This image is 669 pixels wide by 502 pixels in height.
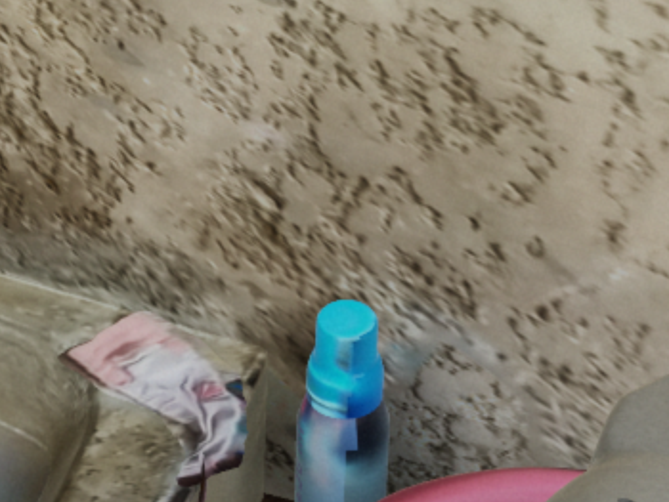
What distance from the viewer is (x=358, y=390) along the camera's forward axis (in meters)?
2.318

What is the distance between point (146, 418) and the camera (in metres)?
2.361

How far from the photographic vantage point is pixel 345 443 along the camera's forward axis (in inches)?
92.10

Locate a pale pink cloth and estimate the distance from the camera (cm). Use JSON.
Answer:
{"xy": [146, 344], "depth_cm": 240.1}

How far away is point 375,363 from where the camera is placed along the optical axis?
2.323 meters
